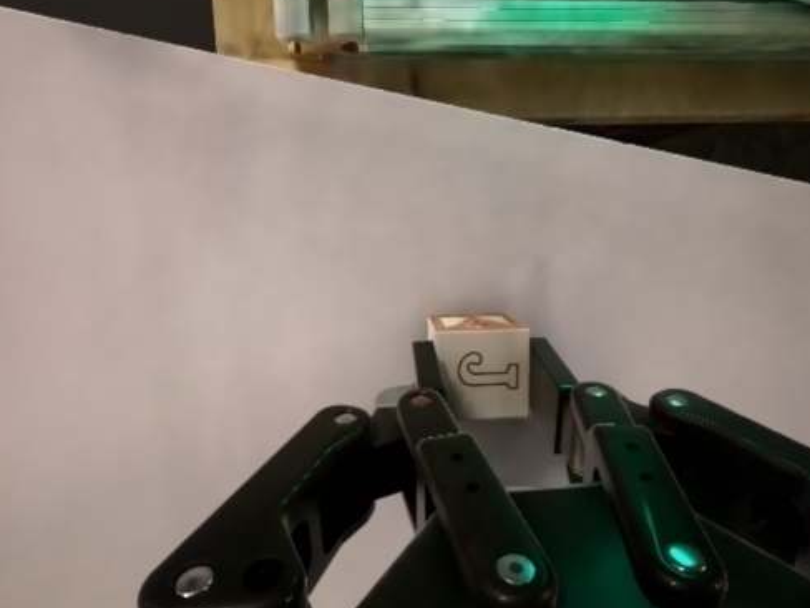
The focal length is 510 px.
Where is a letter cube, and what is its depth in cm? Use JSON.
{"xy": [470, 349], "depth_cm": 16.1}
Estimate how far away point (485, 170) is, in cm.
18.4
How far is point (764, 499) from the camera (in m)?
0.112
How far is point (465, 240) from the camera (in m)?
0.187
